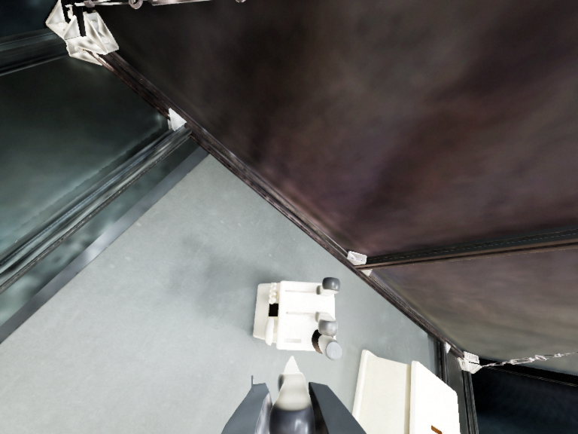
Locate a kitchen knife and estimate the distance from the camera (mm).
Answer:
(323,328), 175 mm

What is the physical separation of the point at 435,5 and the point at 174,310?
0.39 m

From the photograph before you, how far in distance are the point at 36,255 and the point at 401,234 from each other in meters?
0.47

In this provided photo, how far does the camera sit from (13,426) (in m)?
0.17

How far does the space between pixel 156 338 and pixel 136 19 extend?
1.258 feet

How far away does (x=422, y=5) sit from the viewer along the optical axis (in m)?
0.16

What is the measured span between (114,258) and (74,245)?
38mm

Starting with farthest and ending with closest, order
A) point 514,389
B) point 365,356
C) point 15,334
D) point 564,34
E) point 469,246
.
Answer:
point 514,389, point 365,356, point 469,246, point 15,334, point 564,34

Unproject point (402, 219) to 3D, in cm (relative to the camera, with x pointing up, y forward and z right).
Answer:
(-0.4, 33.4, 18.8)

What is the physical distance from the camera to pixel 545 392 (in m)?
0.54

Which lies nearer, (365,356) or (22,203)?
(22,203)

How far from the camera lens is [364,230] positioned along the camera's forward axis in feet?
1.27

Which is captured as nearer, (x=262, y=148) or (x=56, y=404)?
(x=56, y=404)

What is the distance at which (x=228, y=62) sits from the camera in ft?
0.81

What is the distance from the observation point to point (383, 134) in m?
0.24

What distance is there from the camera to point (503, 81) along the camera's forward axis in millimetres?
175

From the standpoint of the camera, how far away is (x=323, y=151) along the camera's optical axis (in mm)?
291

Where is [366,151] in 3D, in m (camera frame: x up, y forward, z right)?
(0.087, 0.268, 0.103)
